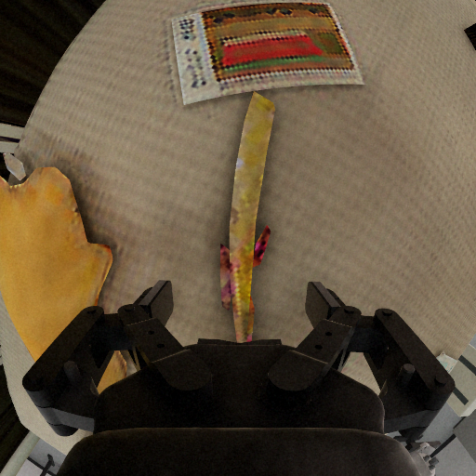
Is the spot at pixel (230, 203) within 0.024 meters of the gripper's line of approach? (yes/no) -> no
Identify whether the spot at pixel (415, 86) is left or right of the gripper in the image. -> Right, no doubt.
how do i move the hand so it points straight at the card at (250, 64), left/right and up/down -> Slide 0.008 meters to the right and 0.158 meters up.
How deep is the spot at pixel (415, 86) relative to the fingertips, in the gripper's pointing direction? -> Approximately 0.024 meters.
Under 0.08 meters from my fingertips to the long thin toy at (246, 207)? (yes/no) -> yes
Check whether the spot at pixel (349, 297) lies right of the TCP. (yes/no) -> yes
